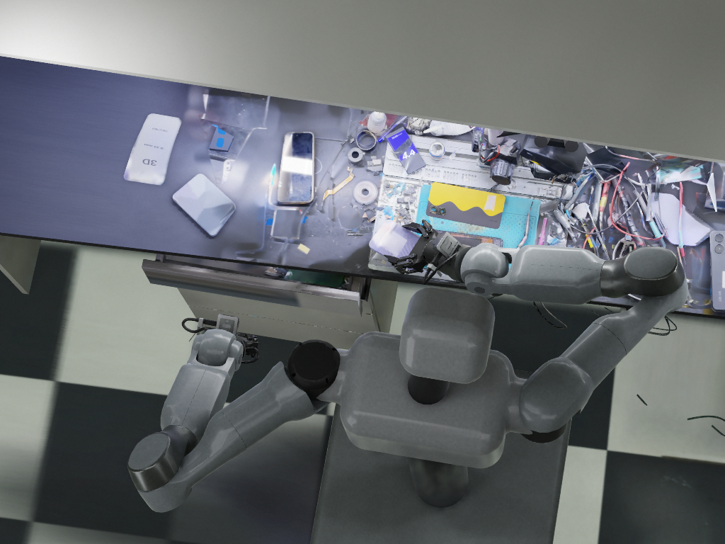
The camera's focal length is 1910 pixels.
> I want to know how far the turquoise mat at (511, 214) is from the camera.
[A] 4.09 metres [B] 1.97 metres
[A] 4.09 metres
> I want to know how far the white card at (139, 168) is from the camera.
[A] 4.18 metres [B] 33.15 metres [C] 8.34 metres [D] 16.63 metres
[A] 4.18 metres
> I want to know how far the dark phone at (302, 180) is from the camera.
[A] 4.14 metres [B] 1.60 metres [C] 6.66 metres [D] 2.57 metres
[A] 4.14 metres
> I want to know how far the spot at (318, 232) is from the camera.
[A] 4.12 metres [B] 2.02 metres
[A] 4.12 metres
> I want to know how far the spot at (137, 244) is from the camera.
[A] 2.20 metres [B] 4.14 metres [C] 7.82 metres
[B] 4.14 metres
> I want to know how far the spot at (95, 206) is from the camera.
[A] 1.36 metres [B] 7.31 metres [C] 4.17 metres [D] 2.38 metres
[C] 4.17 metres
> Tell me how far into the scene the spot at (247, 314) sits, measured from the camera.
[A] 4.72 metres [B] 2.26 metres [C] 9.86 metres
[A] 4.72 metres
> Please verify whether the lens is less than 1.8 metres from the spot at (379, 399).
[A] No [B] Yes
[A] No
